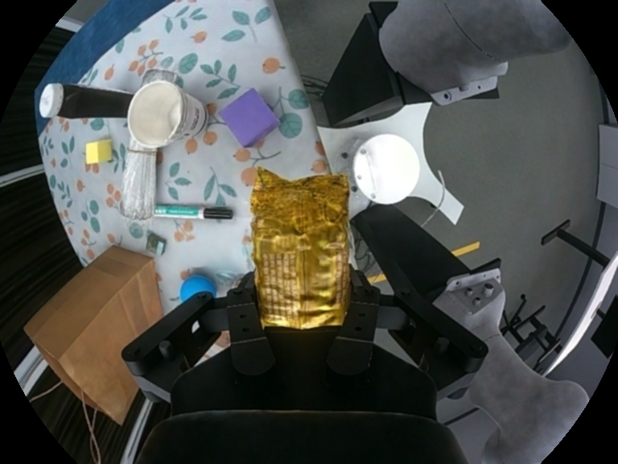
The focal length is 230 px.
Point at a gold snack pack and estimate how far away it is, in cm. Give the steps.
Pixel: (283, 240)
Edges: (252, 248), (349, 248)
Apparent span = 349 - 252 = 97 px
True span ~ 4.9 cm
Depth = focal length * true span / apparent span = 230 * 4.9 / 97 = 11.6 cm
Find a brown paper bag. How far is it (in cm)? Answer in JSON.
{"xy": [128, 282], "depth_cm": 26.7}
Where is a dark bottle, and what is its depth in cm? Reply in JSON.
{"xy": [112, 107], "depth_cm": 19.0}
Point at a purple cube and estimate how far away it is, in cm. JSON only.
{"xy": [245, 123], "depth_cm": 22.5}
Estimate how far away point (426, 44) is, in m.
0.161
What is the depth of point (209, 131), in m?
0.270
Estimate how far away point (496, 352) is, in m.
0.233
